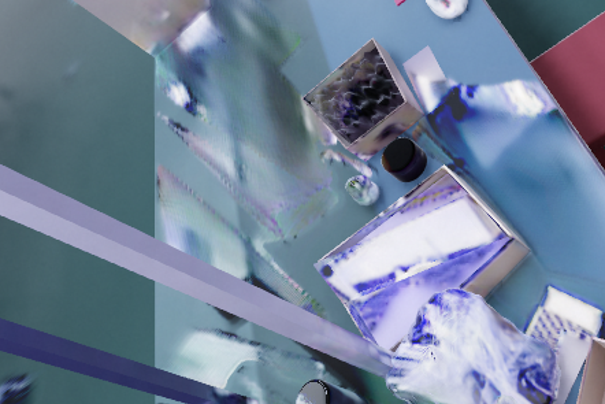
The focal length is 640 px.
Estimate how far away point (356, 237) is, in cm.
115.7
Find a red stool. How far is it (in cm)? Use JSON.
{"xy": [596, 73], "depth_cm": 134.9}
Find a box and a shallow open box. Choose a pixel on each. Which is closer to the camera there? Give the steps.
Box: at (360, 122), depth ~ 133.9 cm
Shallow open box: at (518, 248), depth ~ 97.3 cm
Depths: 97.3 < 133.9
Closer: shallow open box
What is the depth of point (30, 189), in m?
0.58
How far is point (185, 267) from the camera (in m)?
0.69
